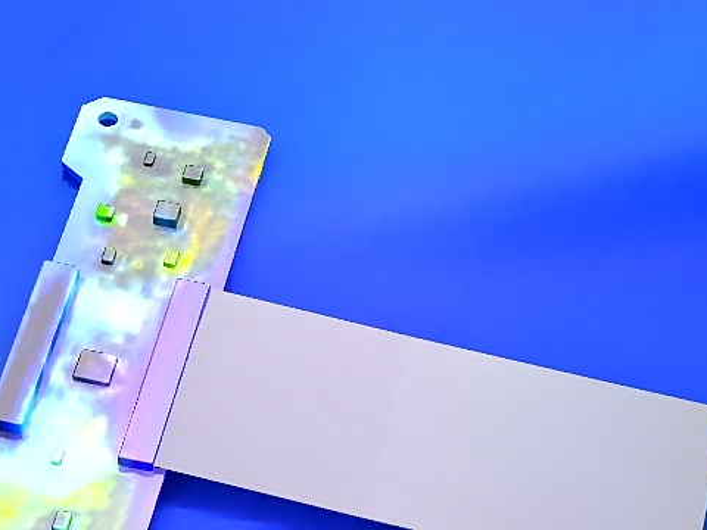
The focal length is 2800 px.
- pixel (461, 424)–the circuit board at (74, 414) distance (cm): 6
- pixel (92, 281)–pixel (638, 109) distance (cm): 11
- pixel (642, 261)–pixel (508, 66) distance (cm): 5
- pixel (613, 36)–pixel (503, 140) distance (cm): 4
